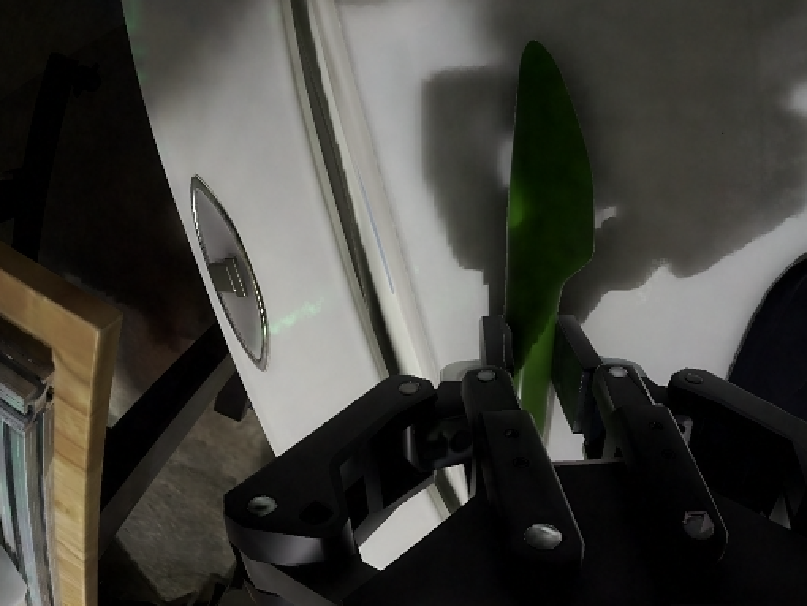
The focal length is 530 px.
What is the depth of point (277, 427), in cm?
27.5
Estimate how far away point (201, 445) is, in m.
1.333
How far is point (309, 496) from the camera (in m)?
0.085
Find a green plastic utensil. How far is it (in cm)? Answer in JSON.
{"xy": [549, 133], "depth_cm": 14.0}
